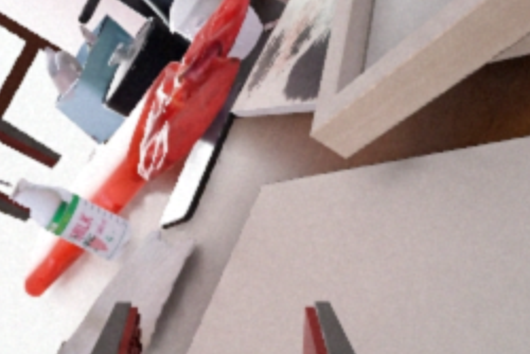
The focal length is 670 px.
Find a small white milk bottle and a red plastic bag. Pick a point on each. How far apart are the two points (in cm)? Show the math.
Small white milk bottle: at (58, 210), depth ≈ 74.4 cm
Red plastic bag: at (196, 109), depth ≈ 69.8 cm
Difference in the image plane ≈ 18.6 cm
Depth difference = 74.4 - 69.8 = 4.6 cm
Total distance = √(difference in the image plane² + depth difference²) = √(18.6² + 4.6²) = 19.2 cm
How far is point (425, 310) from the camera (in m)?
0.269
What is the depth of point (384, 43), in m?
0.331
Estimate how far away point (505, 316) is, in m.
0.231
